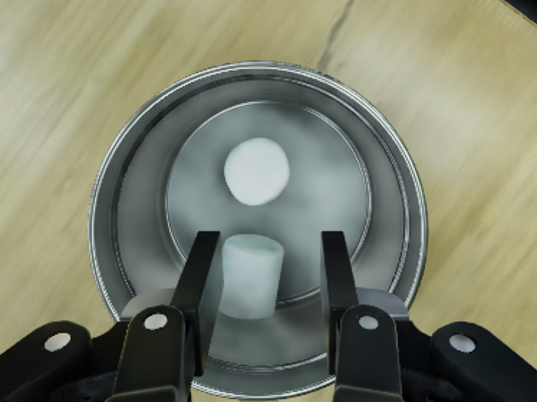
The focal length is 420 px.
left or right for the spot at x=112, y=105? Hmm, left.
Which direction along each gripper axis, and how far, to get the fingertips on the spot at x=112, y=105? The hand-frame displacement from the fingertips to the spot at x=112, y=105 is 8.8 centimeters to the left, 3.0 centimeters up and 10.0 centimeters forward.
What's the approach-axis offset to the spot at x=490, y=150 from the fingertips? I'd say 9.3 centimeters.
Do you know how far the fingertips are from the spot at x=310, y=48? Approximately 12.5 centimeters.
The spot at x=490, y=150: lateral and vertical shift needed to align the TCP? Move 11.5 centimeters to the right and 0.7 centimeters up.
